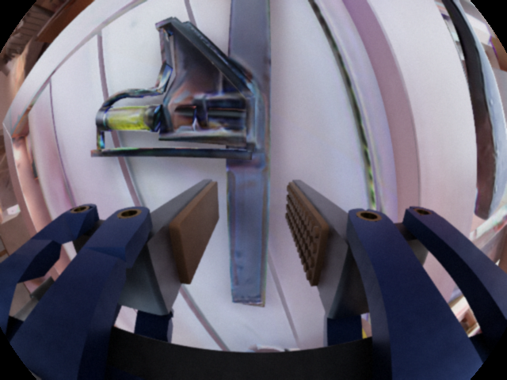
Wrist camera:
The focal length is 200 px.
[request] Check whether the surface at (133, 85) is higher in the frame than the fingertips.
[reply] yes
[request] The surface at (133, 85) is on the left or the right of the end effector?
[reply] left
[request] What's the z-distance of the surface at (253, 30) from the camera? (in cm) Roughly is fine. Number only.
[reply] 9
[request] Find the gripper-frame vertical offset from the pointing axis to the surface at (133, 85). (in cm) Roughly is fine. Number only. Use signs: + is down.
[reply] -7
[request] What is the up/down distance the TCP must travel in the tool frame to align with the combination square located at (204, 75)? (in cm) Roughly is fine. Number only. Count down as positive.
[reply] -7
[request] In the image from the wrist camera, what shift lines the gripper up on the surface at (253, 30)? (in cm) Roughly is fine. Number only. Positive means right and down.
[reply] [0, -10]
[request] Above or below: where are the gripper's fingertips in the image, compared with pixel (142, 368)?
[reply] above
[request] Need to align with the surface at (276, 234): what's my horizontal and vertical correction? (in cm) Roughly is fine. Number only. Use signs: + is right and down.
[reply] [1, 3]
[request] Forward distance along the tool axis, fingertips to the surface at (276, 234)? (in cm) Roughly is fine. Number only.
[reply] 2
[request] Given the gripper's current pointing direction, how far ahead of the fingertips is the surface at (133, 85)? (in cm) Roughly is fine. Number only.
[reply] 2
